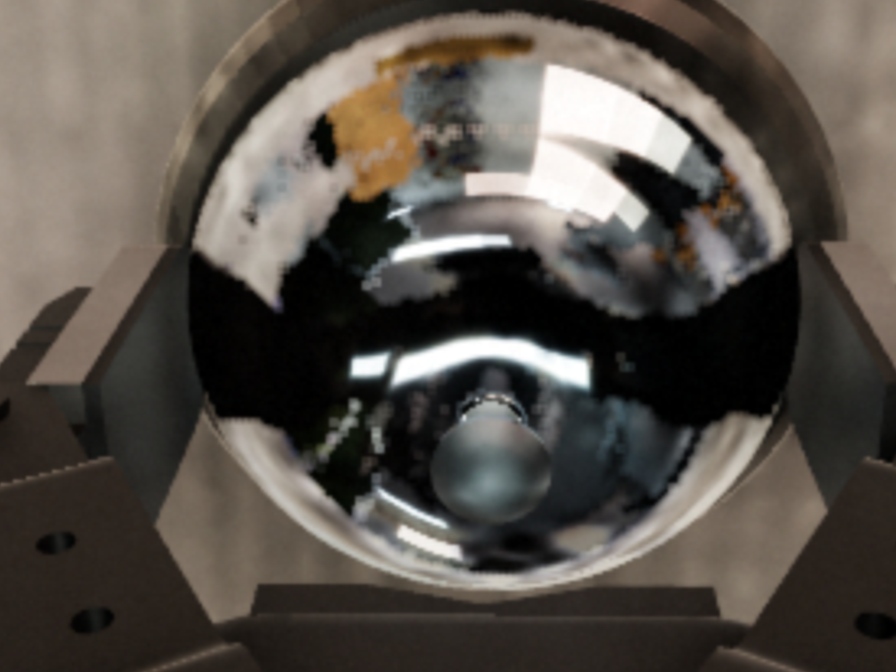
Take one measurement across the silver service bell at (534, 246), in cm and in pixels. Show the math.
True span ≈ 7.4 cm
Endpoints: (192, 344), (833, 162)
Span in pixels = √((833 - 192)² + (344 - 162)²) = 666 px
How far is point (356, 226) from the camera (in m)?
0.128
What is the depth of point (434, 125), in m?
0.131
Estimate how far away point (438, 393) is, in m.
0.128
